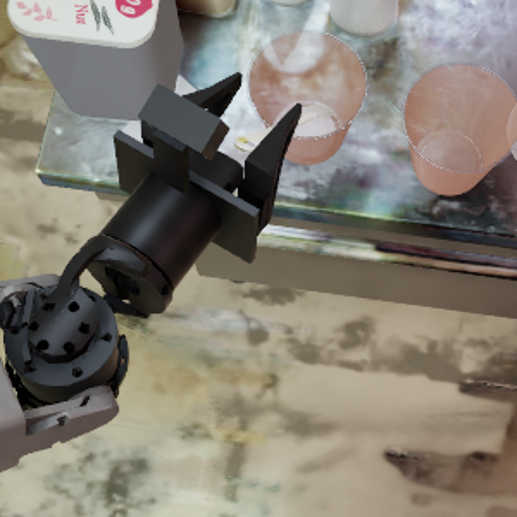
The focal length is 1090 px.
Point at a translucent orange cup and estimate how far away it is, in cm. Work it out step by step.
Position in the image: (454, 112)
Opposite edges: (412, 160), (505, 81)
Size in the image = √((505 − 412)² + (160 − 81)²) = 122 px
Physical size ≈ 9.8 cm
Distance from the camera = focal length × physical size ÷ size in the image = 1090 × 9.8 ÷ 122 = 87.6 cm
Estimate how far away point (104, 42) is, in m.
0.783
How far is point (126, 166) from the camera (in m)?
0.694
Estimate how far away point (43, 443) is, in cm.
60.6
